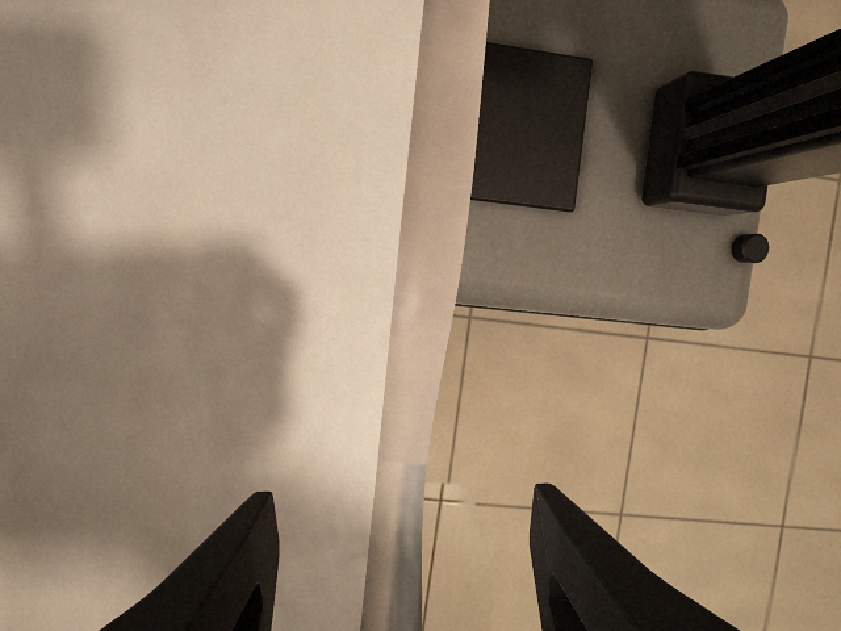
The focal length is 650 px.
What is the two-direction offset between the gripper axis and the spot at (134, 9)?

3.6 inches left / 2.9 inches up.

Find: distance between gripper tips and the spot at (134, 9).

8.2 inches.

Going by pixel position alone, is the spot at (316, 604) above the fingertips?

No.

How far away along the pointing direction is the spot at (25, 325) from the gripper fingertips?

5.0 inches.

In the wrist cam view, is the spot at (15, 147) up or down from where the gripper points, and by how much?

1.2 inches up.

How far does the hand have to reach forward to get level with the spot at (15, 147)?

5.9 inches.

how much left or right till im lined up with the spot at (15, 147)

5.3 inches left.

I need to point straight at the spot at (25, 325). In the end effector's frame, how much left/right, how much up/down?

5.3 inches left / 1.1 inches down.

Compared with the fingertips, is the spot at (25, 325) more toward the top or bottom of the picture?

Top.

